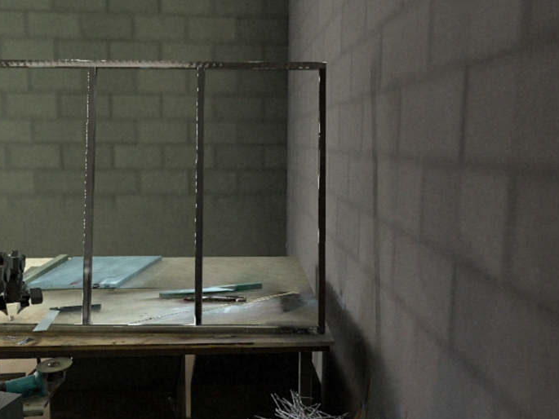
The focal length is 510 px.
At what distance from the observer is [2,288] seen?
1427mm

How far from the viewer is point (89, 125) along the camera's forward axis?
5.759 ft

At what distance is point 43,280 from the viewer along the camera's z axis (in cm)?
225.9

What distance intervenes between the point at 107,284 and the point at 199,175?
2.636 feet

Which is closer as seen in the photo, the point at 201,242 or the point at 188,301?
the point at 201,242

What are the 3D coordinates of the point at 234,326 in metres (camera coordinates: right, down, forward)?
(-0.150, 0.389, 1.700)

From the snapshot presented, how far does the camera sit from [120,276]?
2.337 m

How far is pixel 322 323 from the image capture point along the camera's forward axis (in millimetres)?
1720

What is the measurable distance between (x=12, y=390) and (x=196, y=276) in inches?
24.63

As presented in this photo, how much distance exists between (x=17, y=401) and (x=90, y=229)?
61.2cm

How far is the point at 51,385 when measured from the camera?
60.07 inches

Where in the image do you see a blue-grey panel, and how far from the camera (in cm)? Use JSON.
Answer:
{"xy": [115, 273], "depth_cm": 239.2}

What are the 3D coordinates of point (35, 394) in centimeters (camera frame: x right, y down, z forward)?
(-72.0, 54.5, 150.4)

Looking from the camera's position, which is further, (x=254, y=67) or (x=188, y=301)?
(x=188, y=301)

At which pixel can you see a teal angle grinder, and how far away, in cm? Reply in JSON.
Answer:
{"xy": [28, 385], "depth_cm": 149.2}

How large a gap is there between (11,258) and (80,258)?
1.082 m

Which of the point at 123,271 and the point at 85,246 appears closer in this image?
the point at 85,246

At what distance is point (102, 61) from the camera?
1.767 m

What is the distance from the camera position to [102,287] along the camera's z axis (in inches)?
87.39
